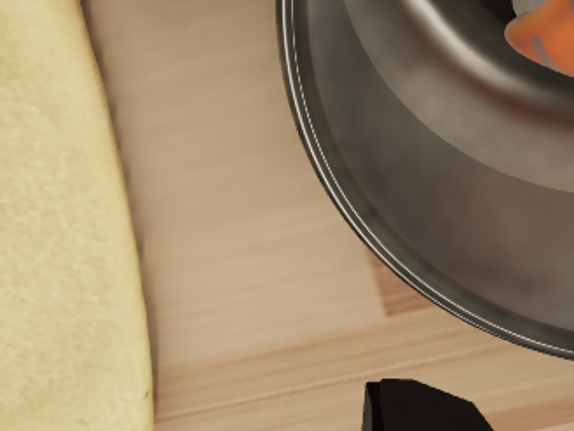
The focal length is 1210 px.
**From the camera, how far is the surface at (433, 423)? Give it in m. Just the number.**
0.126

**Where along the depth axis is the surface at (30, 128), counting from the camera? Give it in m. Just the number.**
0.189

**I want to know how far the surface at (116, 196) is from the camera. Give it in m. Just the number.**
0.200

